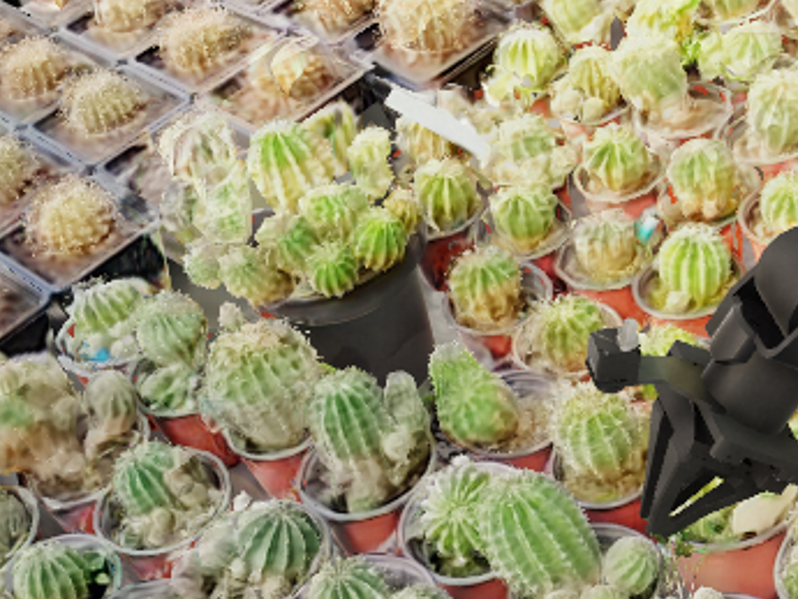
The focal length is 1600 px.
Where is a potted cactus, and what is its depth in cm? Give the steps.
Pixel: (313, 232)
Endpoints: (185, 249), (420, 259)
Span in pixels = sqrt((420 - 185)^2 + (259 - 249)^2) = 235 px
Actual span: about 19.7 cm
Depth = focal length * actual span / span in pixels = 1600 * 19.7 / 235 = 134.1 cm
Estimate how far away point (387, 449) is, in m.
1.24
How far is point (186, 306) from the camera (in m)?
1.42
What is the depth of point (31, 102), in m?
1.80
